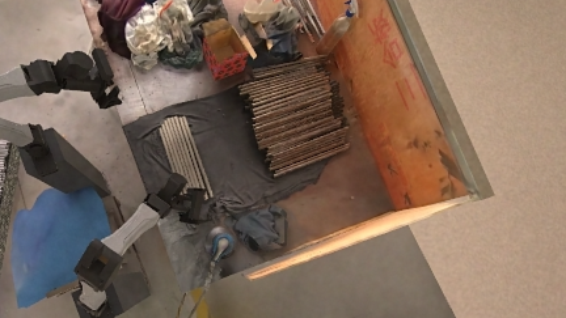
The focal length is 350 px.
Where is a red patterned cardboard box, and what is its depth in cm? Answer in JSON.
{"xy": [223, 35], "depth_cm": 141.2}
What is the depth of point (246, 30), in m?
1.52
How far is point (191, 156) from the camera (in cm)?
136.0
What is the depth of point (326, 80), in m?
1.46
